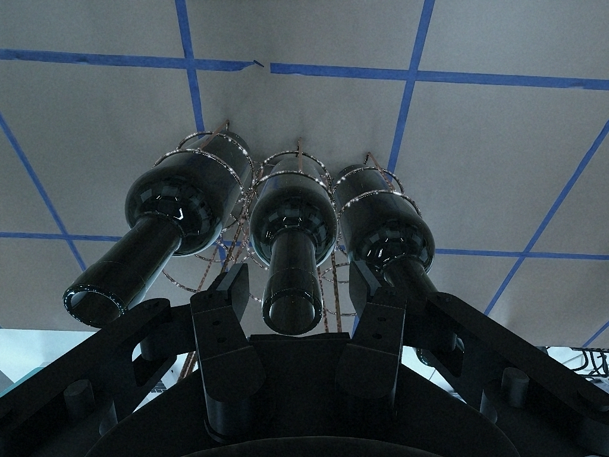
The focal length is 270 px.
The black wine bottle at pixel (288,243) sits 7 inches from the camera.
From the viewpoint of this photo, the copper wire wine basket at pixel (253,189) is 10 inches away.
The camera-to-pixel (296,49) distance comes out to 11 inches.
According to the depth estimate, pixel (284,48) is 11 inches from the camera.
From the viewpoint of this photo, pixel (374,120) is 13 inches away.
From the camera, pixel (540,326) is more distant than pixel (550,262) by 4 inches.
